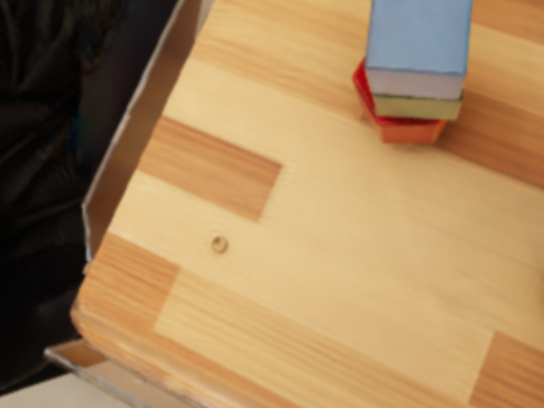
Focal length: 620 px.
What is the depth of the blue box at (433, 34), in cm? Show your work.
True size: about 2.9 cm
Opposite edges: (367, 29), (470, 38)
Size in pixels = sqrt((470 - 367)^2 + (38 - 29)^2) = 103 px
Depth = focal length * true size / size in pixels = 620 * 2.9 / 103 = 17.5 cm
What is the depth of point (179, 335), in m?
0.271
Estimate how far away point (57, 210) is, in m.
0.464
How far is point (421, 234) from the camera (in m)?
0.262
